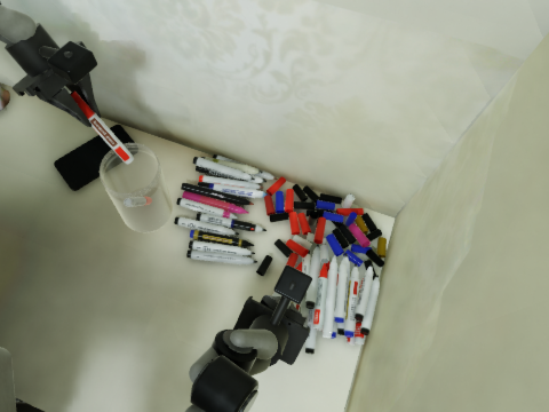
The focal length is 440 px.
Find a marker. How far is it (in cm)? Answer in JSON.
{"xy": [311, 295], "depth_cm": 77.2}
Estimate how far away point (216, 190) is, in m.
0.880
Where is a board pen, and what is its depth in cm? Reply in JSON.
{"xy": [98, 126], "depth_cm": 65.7}
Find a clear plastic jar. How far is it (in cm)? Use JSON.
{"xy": [151, 197], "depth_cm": 73.8}
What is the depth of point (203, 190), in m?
0.868
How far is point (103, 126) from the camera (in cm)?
66.1
